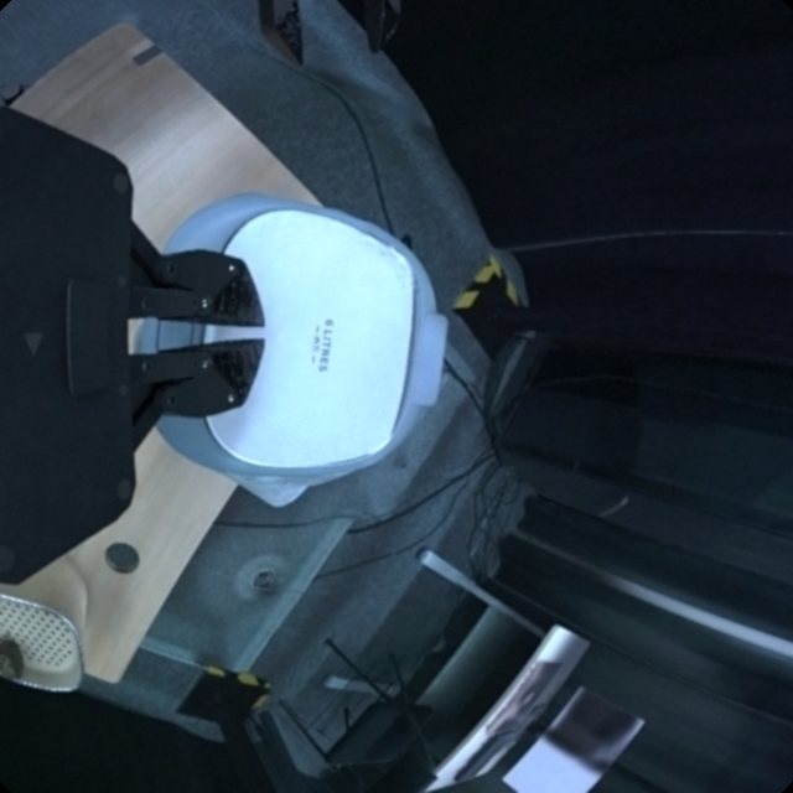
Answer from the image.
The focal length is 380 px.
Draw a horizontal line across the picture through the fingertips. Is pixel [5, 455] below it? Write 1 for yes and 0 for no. 1
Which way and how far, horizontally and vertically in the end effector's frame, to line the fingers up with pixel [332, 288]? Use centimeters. right: 3.0 cm, up: 2.9 cm
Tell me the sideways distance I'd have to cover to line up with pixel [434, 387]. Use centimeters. right: 9.7 cm
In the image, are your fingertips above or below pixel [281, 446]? above
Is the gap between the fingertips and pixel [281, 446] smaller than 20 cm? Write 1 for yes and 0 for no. 1
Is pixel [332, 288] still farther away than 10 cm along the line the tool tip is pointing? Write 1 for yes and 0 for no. 0
